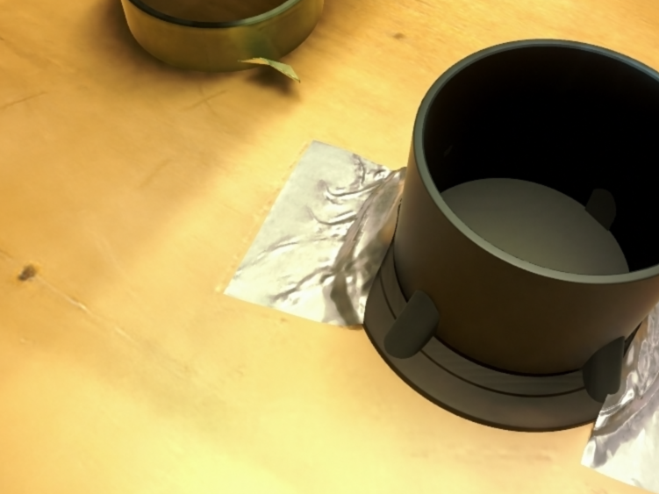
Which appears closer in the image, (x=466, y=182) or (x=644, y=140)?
(x=644, y=140)

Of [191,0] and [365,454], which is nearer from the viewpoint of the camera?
[365,454]

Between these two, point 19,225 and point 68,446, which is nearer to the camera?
point 68,446

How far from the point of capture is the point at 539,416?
0.729 feet

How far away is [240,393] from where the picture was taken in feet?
0.745

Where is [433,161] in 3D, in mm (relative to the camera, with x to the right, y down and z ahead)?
(32, -27, 239)

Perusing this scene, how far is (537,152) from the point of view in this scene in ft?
0.835

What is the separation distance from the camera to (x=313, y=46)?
0.306 meters

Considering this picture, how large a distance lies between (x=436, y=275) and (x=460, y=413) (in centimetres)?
4.6

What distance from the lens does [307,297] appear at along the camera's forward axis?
245 mm

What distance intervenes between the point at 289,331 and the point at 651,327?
4.38 inches

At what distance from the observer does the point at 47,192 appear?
0.264 m

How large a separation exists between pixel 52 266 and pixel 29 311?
17 millimetres

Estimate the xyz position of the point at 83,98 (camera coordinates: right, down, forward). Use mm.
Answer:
(-92, -56, 287)

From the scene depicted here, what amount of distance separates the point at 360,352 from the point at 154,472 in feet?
0.227

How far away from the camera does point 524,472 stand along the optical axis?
8.55 inches

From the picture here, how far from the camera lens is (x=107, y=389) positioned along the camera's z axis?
0.743 ft
